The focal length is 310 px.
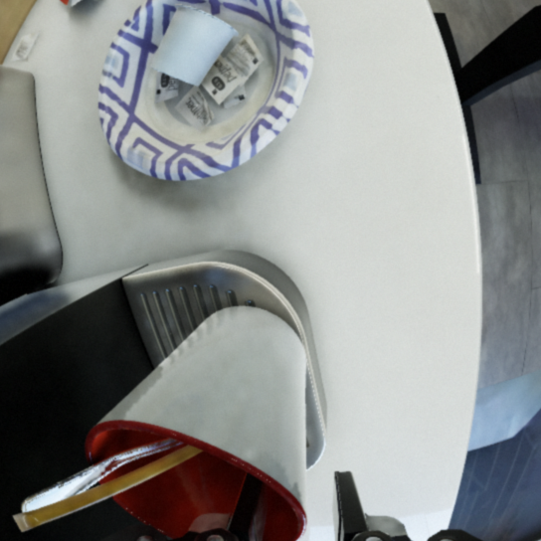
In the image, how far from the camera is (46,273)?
236mm

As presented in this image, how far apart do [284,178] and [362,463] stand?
0.280 meters

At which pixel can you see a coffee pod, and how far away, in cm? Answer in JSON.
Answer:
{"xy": [194, 47], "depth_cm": 14.9}

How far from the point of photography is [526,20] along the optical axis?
304 millimetres

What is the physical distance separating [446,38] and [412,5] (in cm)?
94.0

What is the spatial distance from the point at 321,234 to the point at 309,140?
0.065 metres

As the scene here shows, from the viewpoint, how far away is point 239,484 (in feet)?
0.439

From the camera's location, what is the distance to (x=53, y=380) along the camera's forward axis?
125mm

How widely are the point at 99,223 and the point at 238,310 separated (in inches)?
6.25

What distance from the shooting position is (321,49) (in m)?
0.171

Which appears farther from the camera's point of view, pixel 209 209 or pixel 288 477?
pixel 209 209

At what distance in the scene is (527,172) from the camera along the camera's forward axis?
32.88 inches

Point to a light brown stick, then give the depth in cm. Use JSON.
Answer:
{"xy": [64, 509], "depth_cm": 6.4}

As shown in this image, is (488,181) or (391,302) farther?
(488,181)

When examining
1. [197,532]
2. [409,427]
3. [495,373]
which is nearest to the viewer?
[197,532]

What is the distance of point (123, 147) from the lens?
175 mm

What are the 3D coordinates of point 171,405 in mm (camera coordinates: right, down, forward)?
(-32, 42, 86)

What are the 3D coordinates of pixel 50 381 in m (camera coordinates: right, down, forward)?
(-0.116, 0.055, 0.123)

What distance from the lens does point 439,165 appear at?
7.00 inches
